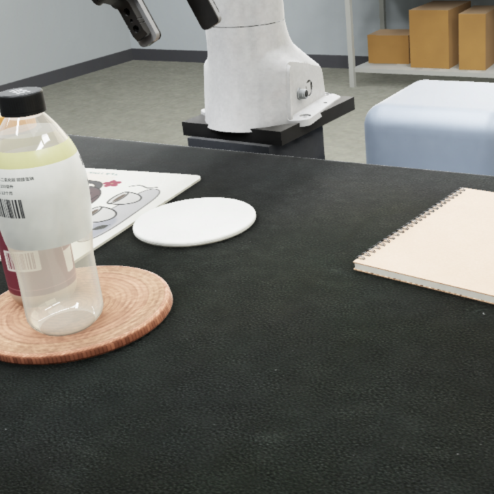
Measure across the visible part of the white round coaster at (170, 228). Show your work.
Physical size ~ 12.4 cm
Opposite edges: (133, 229), (255, 215)
Size in the image = sqrt((255 - 133)**2 + (229 - 215)**2) = 123 px
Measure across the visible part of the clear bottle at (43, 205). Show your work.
Physical size ~ 16.5 cm
Opposite edges: (32, 115), (59, 336)
Size in the image = sqrt((59 - 32)**2 + (336 - 115)**2) = 223 px
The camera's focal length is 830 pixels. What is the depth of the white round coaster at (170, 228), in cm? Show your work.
Distance from the camera = focal length * physical size / size in the image = 830 * 12.4 / 123 = 83.7 cm
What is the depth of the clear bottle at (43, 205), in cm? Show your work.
Distance from the camera = focal length * physical size / size in the image = 830 * 16.5 / 223 = 61.4 cm
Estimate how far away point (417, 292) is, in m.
0.682
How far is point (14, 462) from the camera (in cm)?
50.3
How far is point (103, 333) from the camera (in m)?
0.628
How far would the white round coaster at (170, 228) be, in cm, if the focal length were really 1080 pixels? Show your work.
Distance from the camera = focal length * physical size / size in the image = 1080 * 12.4 / 123 = 108.9 cm
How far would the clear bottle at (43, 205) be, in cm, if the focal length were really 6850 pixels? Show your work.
Distance from the camera = focal length * physical size / size in the image = 6850 * 16.5 / 223 = 506.8 cm
